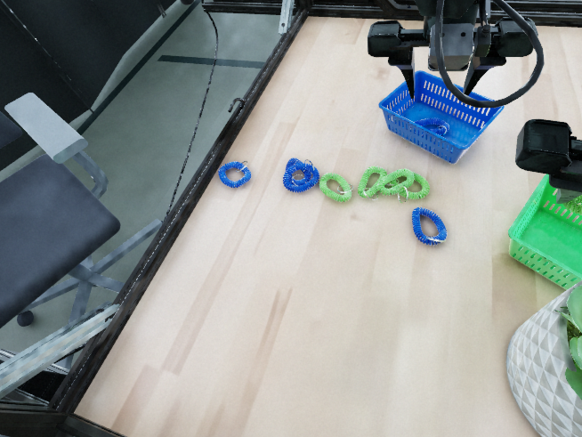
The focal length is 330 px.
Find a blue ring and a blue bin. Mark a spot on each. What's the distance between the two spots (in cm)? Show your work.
Blue ring: at (222, 168), depth ~ 54.8 cm
Blue bin: at (447, 151), depth ~ 49.1 cm
Gap in the image plane ~ 34.9 cm
Depth gap = 54.8 - 49.1 = 5.7 cm
Distance = sqrt(gap in the image plane**2 + depth gap**2) = sqrt(34.9**2 + 5.7**2) = 35.4 cm
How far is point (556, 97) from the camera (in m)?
0.577
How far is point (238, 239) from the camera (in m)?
0.477
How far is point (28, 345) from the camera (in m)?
1.266
